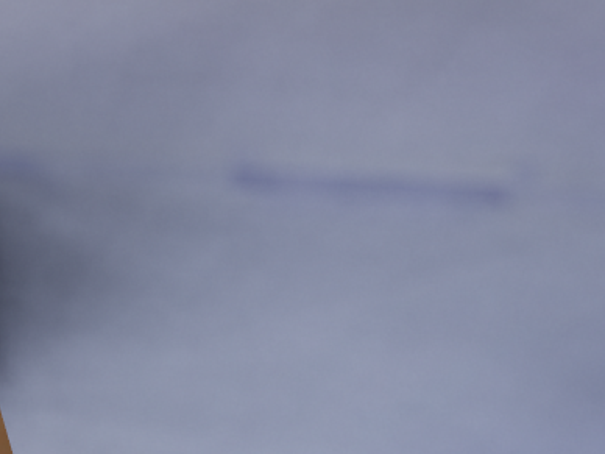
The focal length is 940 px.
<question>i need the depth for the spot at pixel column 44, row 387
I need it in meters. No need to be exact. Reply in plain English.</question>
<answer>Maybe 0.08 m.</answer>
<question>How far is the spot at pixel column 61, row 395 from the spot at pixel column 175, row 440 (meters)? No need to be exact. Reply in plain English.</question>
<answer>~0.01 m</answer>
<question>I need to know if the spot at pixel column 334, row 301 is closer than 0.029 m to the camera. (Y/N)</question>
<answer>N</answer>
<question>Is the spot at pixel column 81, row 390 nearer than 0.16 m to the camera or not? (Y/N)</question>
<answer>Y</answer>
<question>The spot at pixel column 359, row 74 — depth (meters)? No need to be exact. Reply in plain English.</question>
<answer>Looks like 0.06 m.</answer>
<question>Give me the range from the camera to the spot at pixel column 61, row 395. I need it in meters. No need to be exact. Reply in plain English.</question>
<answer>Around 0.08 m.</answer>
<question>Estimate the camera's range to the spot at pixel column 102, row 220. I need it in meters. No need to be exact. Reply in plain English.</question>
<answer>The spot at pixel column 102, row 220 sits about 0.07 m away.</answer>
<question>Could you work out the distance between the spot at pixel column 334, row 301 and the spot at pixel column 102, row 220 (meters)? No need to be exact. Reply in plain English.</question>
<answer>My estimate is 0.02 m.</answer>
